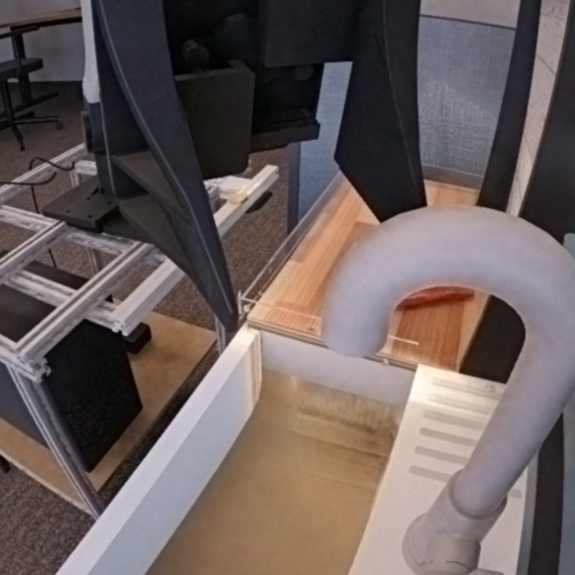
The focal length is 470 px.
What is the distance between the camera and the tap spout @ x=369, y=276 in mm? 155 millimeters
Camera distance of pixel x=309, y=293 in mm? 475 millimeters
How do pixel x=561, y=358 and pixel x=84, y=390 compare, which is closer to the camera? pixel x=561, y=358
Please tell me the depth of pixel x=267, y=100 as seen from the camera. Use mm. 206 millimeters
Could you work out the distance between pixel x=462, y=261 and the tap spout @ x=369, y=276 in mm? 32 millimeters
